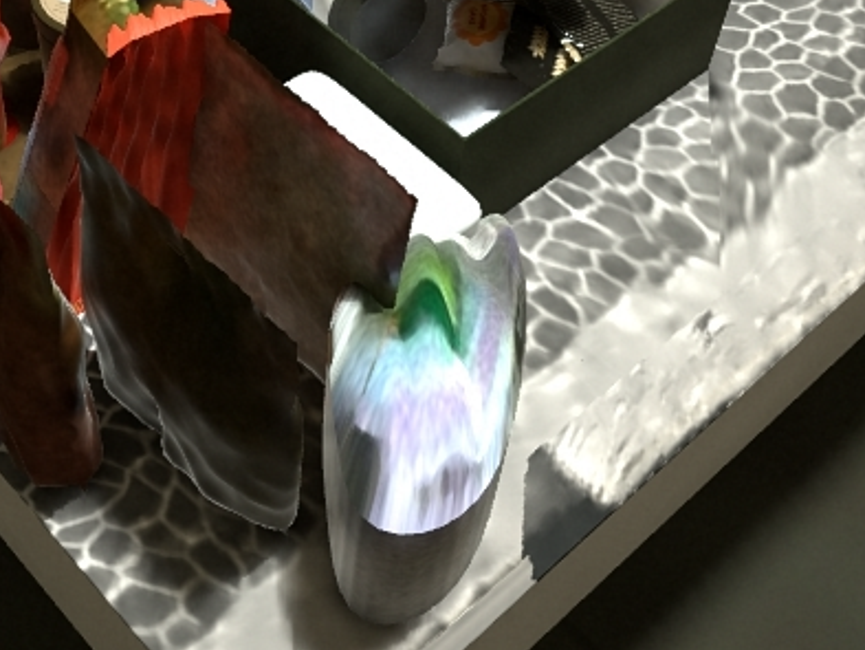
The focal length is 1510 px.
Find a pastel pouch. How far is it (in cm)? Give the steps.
Position in the image: (441, 452)
Edges: (409, 619), (433, 238)
Apparent span = √((433 - 409)² + (619 - 238)²) = 382 px
Actual span ≈ 22.9 cm
Depth = focal length · actual span / apparent span = 1510 · 22.9 / 382 = 90.5 cm
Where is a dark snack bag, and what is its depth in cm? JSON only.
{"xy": [199, 393], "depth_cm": 83.5}
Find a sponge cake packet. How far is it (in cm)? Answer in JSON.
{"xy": [463, 34], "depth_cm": 114.1}
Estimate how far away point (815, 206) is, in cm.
109.8
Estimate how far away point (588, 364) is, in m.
1.007
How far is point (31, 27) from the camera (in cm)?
114.3
